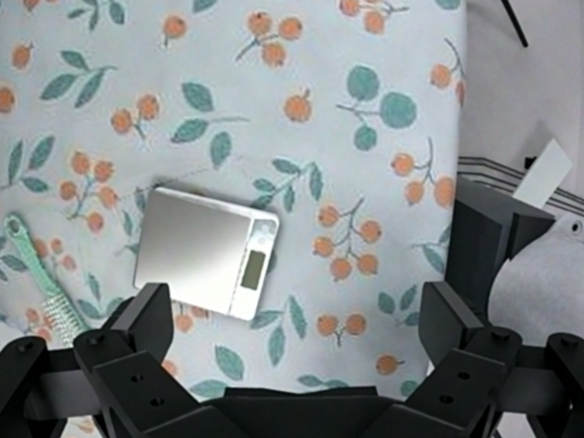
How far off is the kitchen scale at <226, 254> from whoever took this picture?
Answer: 39.2 centimeters
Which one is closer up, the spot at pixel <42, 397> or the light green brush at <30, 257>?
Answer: the spot at pixel <42, 397>
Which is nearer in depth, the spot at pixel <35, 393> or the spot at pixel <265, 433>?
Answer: the spot at pixel <265, 433>
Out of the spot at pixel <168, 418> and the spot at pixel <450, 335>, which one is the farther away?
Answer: the spot at pixel <450, 335>
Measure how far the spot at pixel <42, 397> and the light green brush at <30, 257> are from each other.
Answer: 38.3 centimeters
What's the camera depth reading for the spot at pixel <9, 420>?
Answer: 7.0 centimeters
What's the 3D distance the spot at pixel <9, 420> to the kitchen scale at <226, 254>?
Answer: 32.3 centimeters
